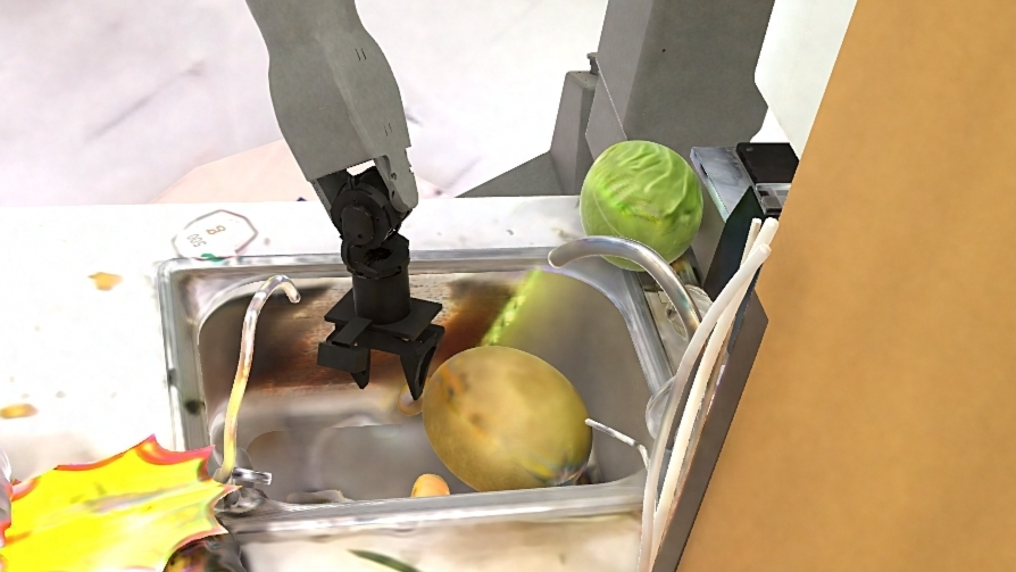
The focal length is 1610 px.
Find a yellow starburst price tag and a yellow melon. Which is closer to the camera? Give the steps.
Yellow starburst price tag: pixel (113, 525), depth ≈ 142.9 cm
Yellow melon: pixel (493, 399), depth ≈ 171.7 cm
Comparison: 142.9 < 171.7
Answer: yellow starburst price tag
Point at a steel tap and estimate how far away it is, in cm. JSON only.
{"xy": [688, 315], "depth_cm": 144.9}
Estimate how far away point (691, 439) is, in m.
1.249
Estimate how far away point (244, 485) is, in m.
1.722
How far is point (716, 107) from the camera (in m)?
1.976
